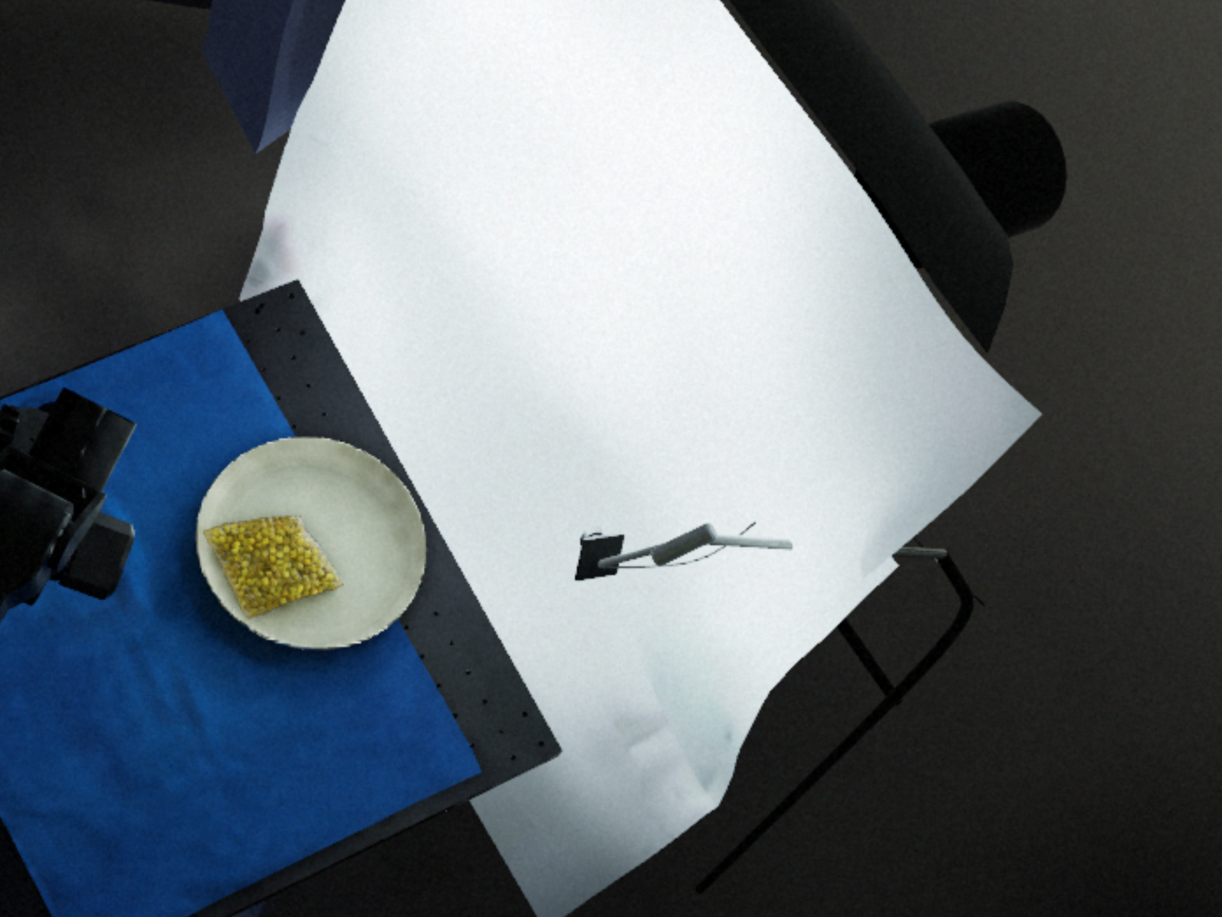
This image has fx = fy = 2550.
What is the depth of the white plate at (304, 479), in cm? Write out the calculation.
True span ≈ 19.8 cm
Opposite edges: (196, 543), (425, 543)
Apparent span = 425 − 196 = 229 px
Distance = focal length × true span ÷ apparent span = 2550 × 19.8 ÷ 229 = 220.5 cm
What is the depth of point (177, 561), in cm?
219.0
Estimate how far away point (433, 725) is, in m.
2.199
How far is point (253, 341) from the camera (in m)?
2.281
